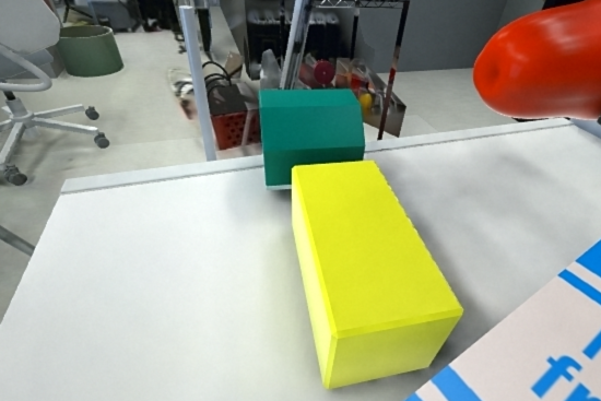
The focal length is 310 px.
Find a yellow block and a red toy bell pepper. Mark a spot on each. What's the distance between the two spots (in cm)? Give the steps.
Yellow block: at (344, 217), depth ≈ 8.5 cm
Red toy bell pepper: at (597, 33), depth ≈ 10.8 cm
Difference in the image plane ≈ 10.8 cm
Depth difference = 10.8 − 8.5 = 2.3 cm
Straight-line distance = √(difference in the image plane² + depth difference²) = √(10.8² + 2.3²) = 11.0 cm
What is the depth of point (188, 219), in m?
0.120
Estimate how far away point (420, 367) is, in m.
0.081
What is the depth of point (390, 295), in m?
0.067
